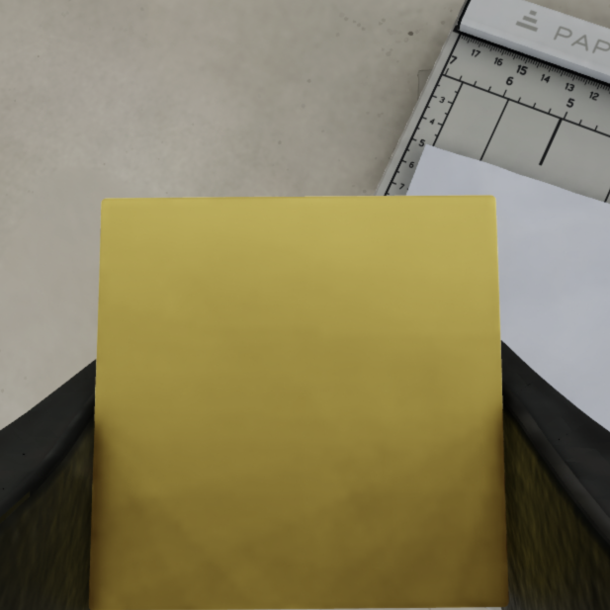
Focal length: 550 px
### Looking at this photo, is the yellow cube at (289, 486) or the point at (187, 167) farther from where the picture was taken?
the point at (187, 167)

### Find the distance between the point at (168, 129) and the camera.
approx. 28.1 cm

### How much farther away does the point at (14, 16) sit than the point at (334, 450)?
approx. 22.3 cm

